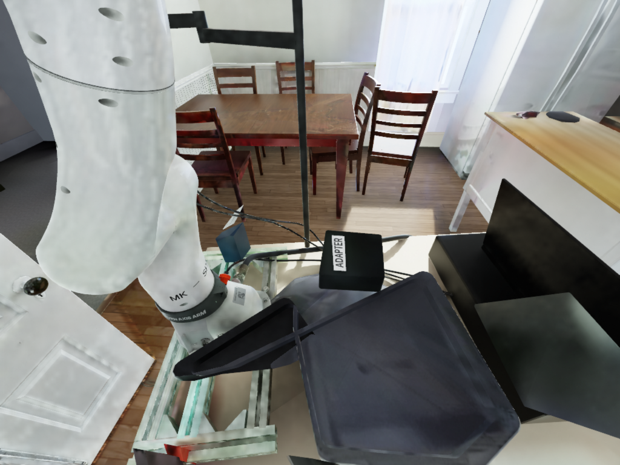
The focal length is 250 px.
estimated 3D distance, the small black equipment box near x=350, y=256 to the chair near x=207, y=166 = 73.3 inches
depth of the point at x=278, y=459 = 17.7 inches
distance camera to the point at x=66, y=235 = 10.1 inches
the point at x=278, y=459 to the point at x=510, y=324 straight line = 18.8 inches
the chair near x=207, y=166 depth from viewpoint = 79.3 inches
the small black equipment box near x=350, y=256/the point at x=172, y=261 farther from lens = the small black equipment box near x=350, y=256
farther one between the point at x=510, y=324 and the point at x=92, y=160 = the point at x=510, y=324
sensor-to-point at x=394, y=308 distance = 19.0 inches
